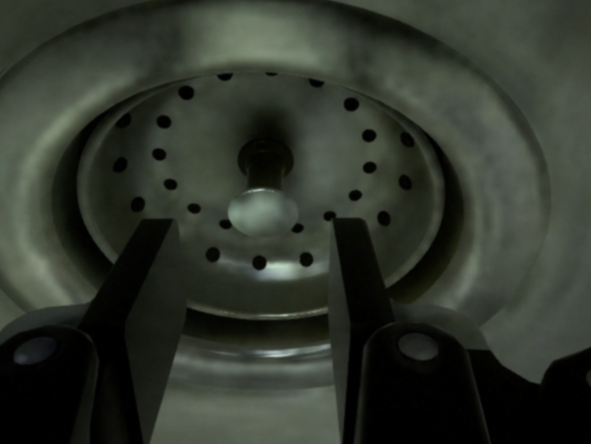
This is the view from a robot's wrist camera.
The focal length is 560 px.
- What's the z-distance of point (456, 345) from the camera?
- Relative to the camera, point (456, 345) sits at a depth of 6 centimeters.
- What's the z-distance of point (62, 176) from the camera?
- Relative to the camera, point (62, 176) sits at a depth of 12 centimeters.
- What's the z-distance of point (315, 398) from the camera?
- Relative to the camera, point (315, 398) sits at a depth of 16 centimeters.
- What's the z-distance of point (340, 57) from the camera?
- Relative to the camera, point (340, 57) sits at a depth of 8 centimeters.
- What's the z-distance of point (391, 34) from the camera?
- Relative to the camera, point (391, 34) sits at a depth of 8 centimeters.
- What's the z-distance of point (45, 292) from the camera?
- Relative to the camera, point (45, 292) sits at a depth of 12 centimeters.
- At what distance from the camera does point (417, 27) appear?
- Relative to the camera, point (417, 27) sits at a depth of 8 centimeters.
- Distance between point (456, 345) and point (340, 57) please
- The 3D distance between point (456, 345) and point (340, 57) comes to 4 centimeters.
